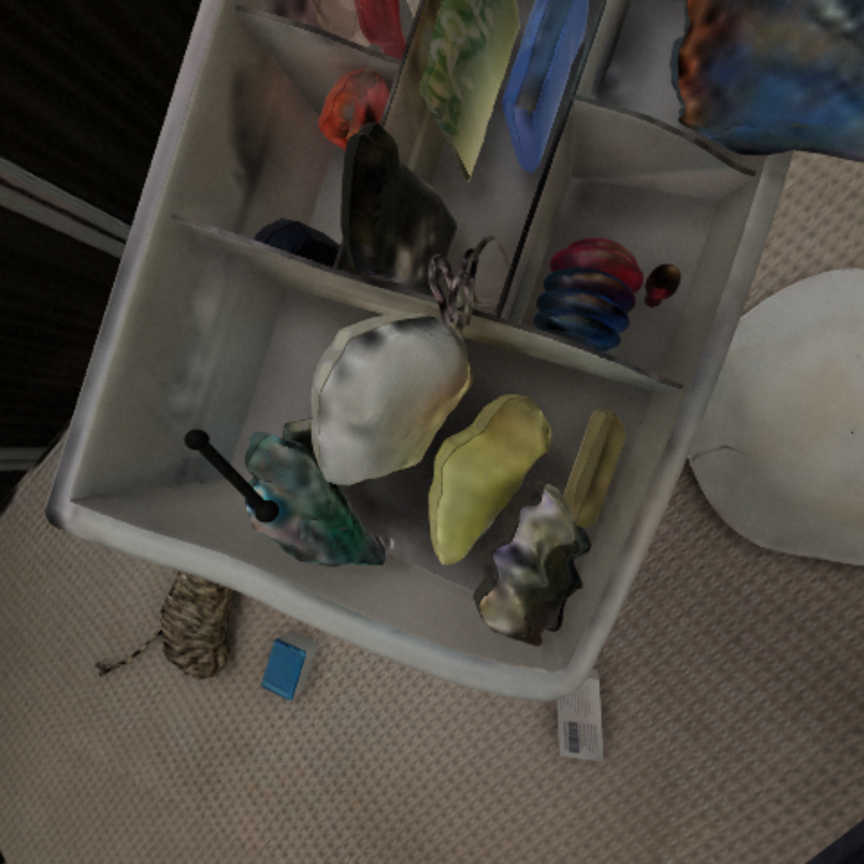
1. Give me the range from the camera to the yellow packet at pixel x=499, y=432. (Unit: mm) Digits only.
102
2. What does the yellow packet at pixel x=499, y=432 measure across? (Unit: mm) Digits only.
22
3. How long do you think the yellow packet at pixel x=499, y=432 is? (Unit: mm) Digits only.
42
